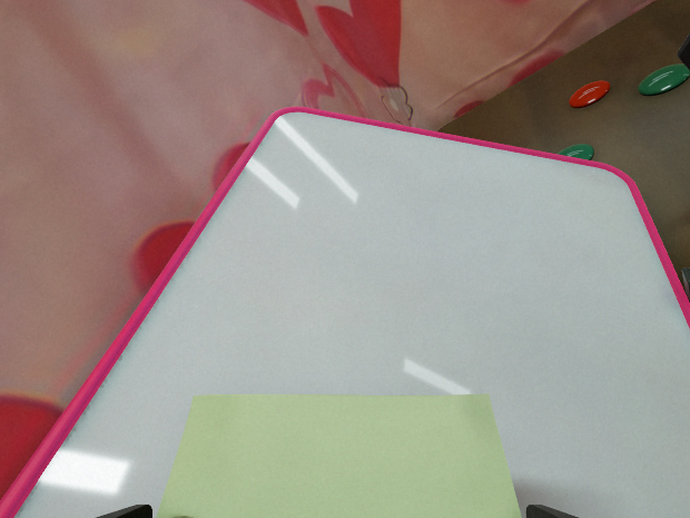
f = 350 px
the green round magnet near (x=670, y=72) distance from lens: 34.4 cm
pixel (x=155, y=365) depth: 16.1 cm
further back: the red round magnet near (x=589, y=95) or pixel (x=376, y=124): The red round magnet near (x=589, y=95)
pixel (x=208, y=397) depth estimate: 8.9 cm
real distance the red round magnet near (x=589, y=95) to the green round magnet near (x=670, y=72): 6.9 cm
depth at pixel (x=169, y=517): 7.0 cm
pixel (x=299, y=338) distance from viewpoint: 17.5 cm
